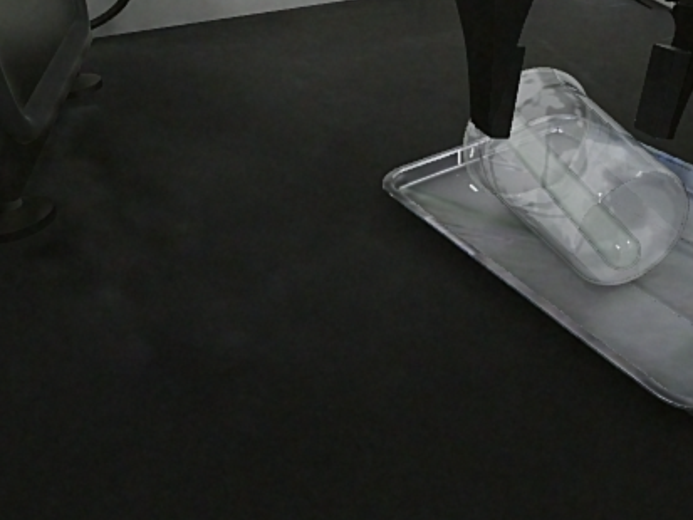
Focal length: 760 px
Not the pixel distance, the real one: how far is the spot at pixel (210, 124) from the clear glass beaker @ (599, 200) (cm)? Approximately 35.3 centimeters.
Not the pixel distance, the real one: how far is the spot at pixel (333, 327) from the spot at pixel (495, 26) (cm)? Approximately 15.5 centimeters.
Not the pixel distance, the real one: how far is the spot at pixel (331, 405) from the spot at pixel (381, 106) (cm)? Approximately 31.7 centimeters.
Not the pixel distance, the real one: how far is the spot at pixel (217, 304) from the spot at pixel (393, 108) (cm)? Approximately 25.0 centimeters.
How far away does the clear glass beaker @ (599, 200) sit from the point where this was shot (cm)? The camera is 31.4 centimeters from the clear glass beaker @ (599, 200).
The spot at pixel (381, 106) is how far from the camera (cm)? Approximately 57.6 centimeters.
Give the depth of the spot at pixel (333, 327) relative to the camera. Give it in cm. About 35.8 centimeters.
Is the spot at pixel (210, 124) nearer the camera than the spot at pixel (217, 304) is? nope
